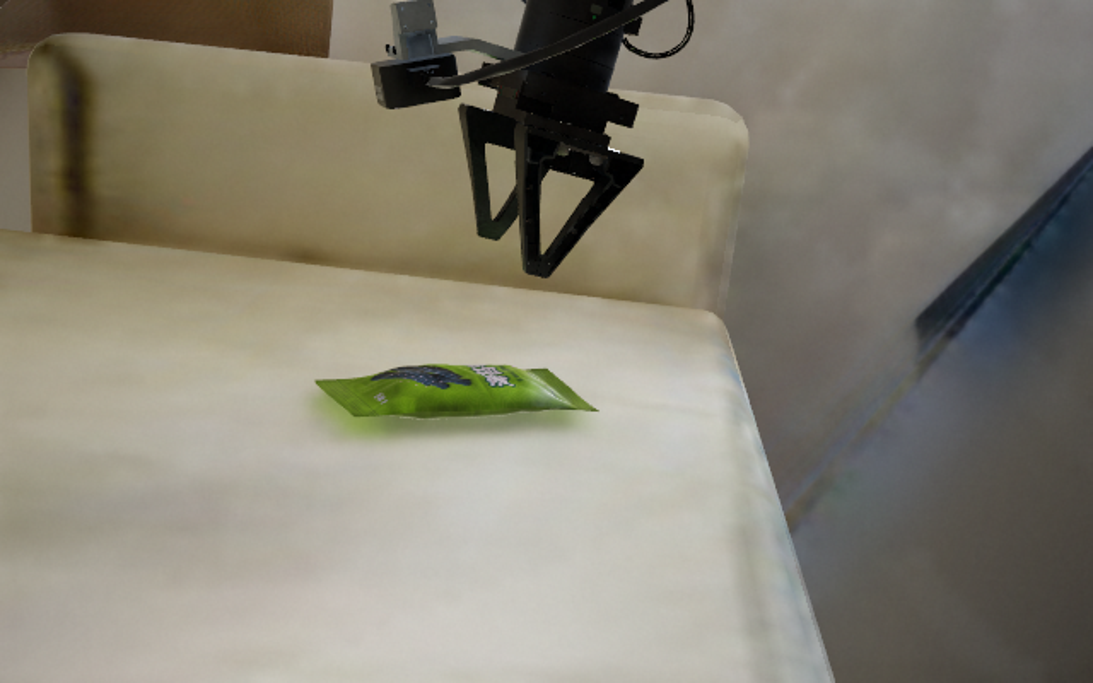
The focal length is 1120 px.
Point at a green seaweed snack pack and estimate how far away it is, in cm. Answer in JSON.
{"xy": [427, 388], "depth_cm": 62.0}
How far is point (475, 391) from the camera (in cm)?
62.7
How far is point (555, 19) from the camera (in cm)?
59.5
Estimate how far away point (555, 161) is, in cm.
58.4
